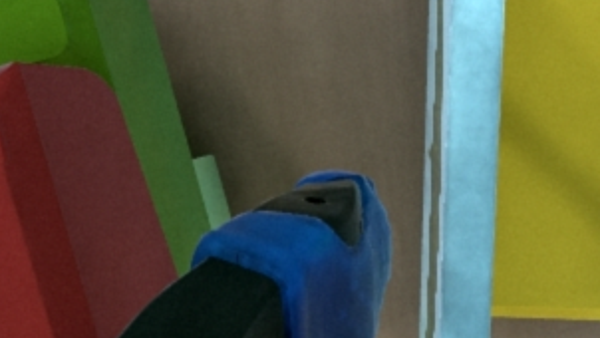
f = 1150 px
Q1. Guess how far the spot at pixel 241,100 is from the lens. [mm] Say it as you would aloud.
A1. Two hundred thirty-one millimetres

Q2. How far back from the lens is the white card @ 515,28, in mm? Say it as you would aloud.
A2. Two hundred millimetres

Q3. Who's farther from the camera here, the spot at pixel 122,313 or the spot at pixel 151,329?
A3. The spot at pixel 122,313

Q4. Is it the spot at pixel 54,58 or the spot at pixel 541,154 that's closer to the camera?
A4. The spot at pixel 54,58

